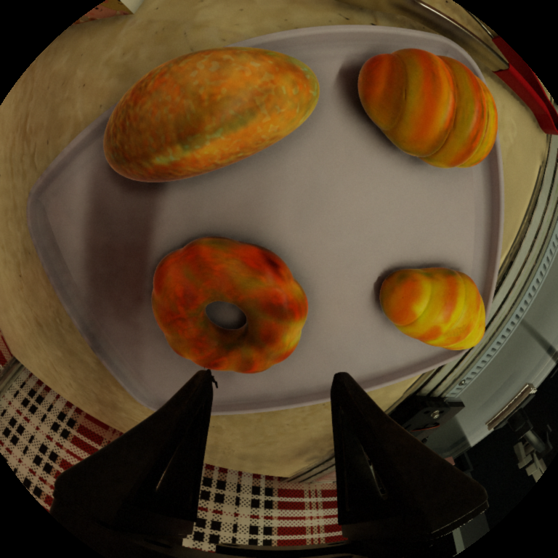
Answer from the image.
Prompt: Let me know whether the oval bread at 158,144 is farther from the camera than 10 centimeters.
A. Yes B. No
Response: B. No

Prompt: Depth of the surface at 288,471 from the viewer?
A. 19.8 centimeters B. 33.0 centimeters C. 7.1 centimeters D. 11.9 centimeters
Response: B. 33.0 centimeters

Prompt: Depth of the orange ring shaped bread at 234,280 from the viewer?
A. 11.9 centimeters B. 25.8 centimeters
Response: A. 11.9 centimeters

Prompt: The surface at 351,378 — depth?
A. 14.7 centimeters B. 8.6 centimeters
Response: B. 8.6 centimeters

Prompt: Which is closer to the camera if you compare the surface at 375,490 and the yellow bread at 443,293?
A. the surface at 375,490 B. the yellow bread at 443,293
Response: A. the surface at 375,490

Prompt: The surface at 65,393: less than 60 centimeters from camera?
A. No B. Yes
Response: B. Yes

